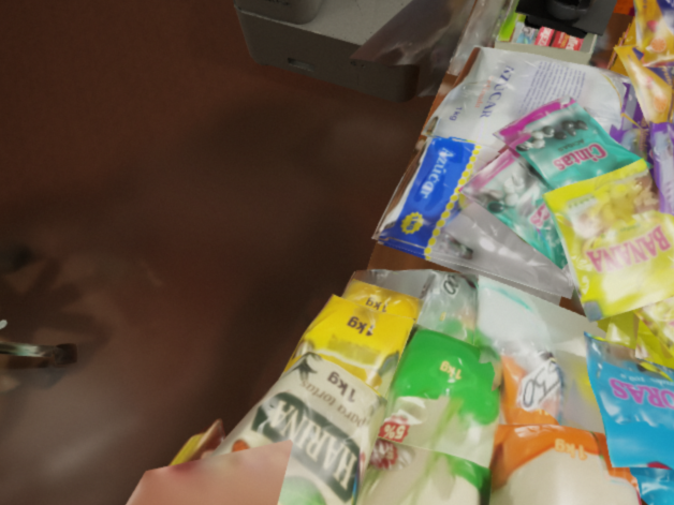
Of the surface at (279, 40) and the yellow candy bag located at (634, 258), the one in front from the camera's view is the yellow candy bag located at (634, 258).
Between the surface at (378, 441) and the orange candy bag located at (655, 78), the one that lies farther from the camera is the orange candy bag located at (655, 78).
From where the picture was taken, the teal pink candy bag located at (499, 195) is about 0.56 m away.
